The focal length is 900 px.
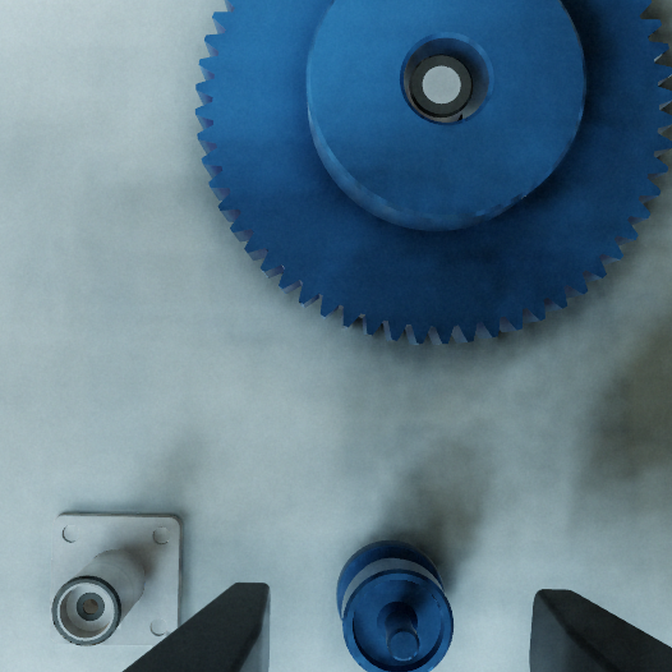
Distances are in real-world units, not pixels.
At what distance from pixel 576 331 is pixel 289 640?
0.059 metres

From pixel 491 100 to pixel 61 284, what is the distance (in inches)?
2.50

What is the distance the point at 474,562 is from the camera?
0.411 ft

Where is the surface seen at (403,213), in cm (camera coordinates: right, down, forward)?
(0.8, -1.5, 10.7)

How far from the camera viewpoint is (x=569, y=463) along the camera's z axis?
4.95 inches

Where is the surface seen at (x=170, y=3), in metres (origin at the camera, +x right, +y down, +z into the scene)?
(-0.023, -0.047, 0.126)

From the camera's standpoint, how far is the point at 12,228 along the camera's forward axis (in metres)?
0.125

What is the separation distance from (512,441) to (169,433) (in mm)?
48

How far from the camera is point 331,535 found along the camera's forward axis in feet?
0.411

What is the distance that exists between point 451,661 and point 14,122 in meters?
0.097

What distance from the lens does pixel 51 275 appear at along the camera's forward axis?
125 mm

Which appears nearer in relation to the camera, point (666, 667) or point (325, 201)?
point (666, 667)

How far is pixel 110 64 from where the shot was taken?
126mm

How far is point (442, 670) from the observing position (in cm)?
12.5

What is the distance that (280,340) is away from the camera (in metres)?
0.126

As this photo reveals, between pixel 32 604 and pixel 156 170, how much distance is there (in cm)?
6.3

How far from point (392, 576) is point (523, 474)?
27 mm

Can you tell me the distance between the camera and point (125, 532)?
0.123 meters

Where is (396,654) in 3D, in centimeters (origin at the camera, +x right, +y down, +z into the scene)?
(0.7, 3.6, 10.3)

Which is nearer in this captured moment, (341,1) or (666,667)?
(666,667)
